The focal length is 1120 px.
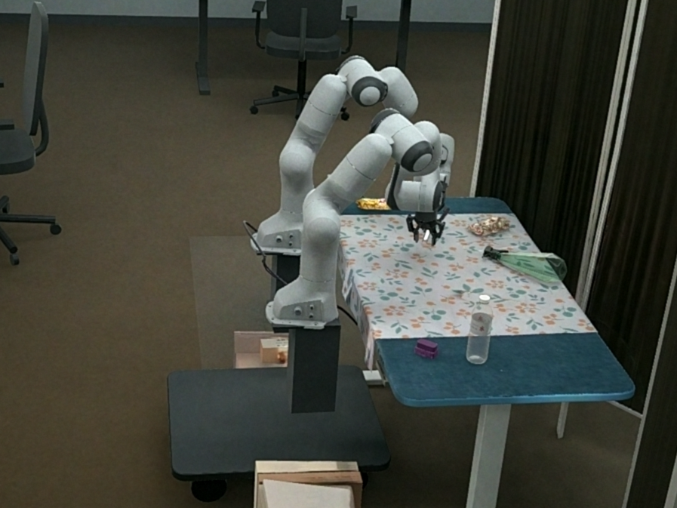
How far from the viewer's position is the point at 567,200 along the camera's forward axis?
4392 millimetres

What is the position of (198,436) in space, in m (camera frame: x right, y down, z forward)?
(-0.471, 0.616, 3.789)

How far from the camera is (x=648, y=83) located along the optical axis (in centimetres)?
357.5

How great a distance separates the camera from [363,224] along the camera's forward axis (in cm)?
410.6

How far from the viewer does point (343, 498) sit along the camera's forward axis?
342.8cm

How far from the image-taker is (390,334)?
3403 millimetres

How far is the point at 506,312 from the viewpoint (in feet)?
11.721

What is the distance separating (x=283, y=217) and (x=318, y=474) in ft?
2.879

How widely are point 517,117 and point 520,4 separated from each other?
431 mm

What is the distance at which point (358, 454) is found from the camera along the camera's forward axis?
3754mm

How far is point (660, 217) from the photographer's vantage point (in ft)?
12.111

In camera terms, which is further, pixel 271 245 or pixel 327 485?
pixel 271 245

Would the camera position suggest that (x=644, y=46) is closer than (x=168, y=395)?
Yes

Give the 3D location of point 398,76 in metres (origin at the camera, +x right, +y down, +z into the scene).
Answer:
(0.197, -0.580, 3.665)

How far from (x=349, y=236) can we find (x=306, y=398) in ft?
2.334

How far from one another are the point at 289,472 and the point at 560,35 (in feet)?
6.144

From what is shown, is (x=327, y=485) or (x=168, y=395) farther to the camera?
(x=168, y=395)
